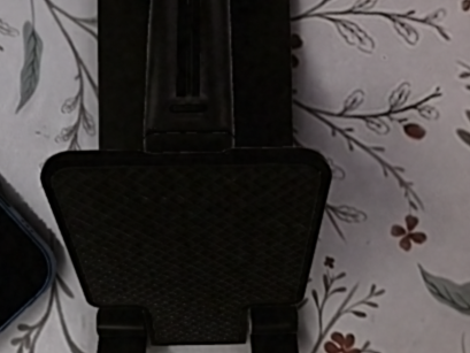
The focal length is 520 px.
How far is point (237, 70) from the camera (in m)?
0.191
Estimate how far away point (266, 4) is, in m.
0.192
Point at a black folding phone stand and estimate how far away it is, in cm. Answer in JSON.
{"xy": [182, 20], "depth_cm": 16.3}
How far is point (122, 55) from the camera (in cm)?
19.1
